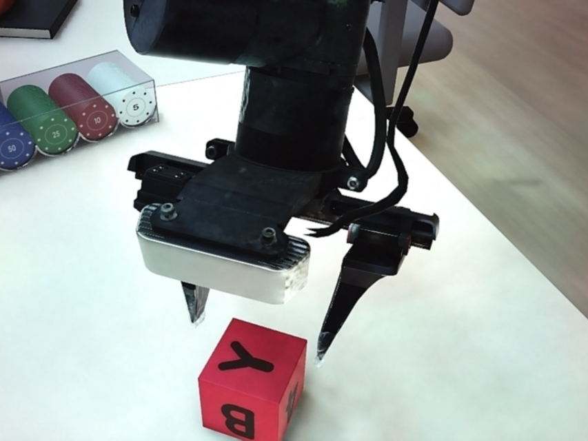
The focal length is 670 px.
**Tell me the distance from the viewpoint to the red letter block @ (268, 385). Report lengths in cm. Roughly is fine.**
Around 38 centimetres.

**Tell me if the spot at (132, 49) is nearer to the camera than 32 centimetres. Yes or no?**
No.

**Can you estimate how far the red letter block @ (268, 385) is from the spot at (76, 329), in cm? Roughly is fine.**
Around 17 centimetres.

